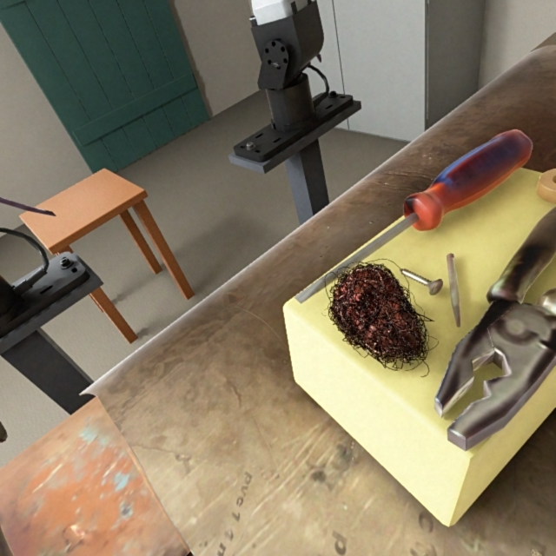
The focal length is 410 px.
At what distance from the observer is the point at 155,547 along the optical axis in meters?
0.241

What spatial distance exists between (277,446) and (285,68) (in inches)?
17.65

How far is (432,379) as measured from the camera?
0.605 ft

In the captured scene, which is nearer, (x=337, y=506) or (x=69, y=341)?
(x=337, y=506)

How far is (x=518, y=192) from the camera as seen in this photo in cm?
26.3

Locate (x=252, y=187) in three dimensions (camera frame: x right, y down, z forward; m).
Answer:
(-0.129, -0.456, 2.042)

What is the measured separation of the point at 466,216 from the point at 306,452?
0.181m

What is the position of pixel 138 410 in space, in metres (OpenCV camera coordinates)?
(-0.107, 0.101, 0.311)

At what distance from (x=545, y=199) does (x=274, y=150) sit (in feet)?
1.229

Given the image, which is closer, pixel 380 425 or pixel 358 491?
pixel 380 425

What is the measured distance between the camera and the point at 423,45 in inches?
62.58

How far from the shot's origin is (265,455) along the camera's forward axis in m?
0.264

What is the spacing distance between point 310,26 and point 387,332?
0.469 meters

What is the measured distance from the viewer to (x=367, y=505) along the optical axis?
0.229 meters

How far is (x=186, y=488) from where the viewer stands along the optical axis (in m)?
0.260

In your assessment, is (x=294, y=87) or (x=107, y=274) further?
(x=107, y=274)

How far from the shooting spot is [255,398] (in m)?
0.294
